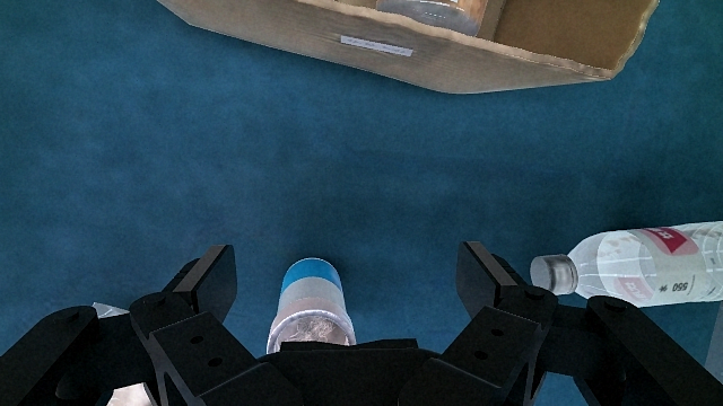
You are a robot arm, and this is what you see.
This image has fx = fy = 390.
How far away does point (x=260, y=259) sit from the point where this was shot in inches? 12.4
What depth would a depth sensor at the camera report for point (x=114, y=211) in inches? 11.6
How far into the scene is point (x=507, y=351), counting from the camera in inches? 2.9
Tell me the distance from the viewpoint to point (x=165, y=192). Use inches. 11.6
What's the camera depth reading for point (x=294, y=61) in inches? 11.3
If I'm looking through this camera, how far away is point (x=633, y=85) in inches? 12.6
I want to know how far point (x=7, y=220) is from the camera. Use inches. 11.3
